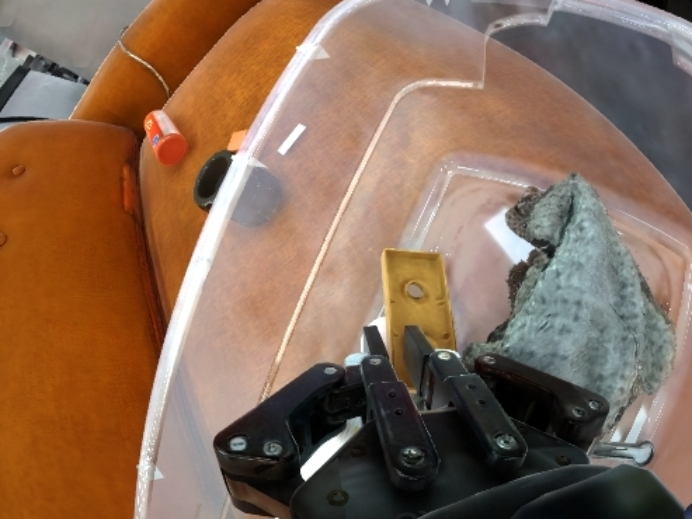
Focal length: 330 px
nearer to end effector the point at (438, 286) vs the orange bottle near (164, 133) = the point at (438, 286)
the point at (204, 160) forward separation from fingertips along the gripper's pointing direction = 27 cm
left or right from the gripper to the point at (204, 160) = left
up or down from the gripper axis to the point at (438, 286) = up
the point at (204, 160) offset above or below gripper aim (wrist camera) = up: 14 cm
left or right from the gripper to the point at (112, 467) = left
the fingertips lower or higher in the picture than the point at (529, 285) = lower
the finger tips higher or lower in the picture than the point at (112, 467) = higher
